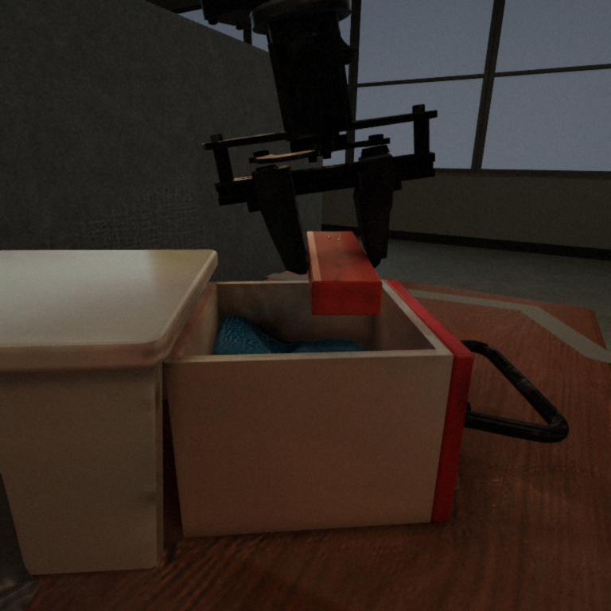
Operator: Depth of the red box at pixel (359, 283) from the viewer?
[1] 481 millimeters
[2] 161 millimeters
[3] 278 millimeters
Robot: [2] 161 millimeters
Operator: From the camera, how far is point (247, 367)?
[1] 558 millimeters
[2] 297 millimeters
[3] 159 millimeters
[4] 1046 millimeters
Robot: [3] 159 millimeters
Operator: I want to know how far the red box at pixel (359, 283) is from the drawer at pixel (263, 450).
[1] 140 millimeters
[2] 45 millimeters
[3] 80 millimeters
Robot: [3] 80 millimeters
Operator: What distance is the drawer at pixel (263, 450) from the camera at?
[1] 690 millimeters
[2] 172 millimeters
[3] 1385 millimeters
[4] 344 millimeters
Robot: [2] 172 millimeters
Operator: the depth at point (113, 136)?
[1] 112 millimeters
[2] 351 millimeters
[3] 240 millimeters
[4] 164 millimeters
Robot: [2] 351 millimeters
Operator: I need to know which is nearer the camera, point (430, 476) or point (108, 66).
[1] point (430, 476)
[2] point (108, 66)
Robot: [1] point (430, 476)
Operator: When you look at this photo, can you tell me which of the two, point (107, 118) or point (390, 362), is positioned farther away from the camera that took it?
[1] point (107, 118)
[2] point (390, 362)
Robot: [1] point (107, 118)
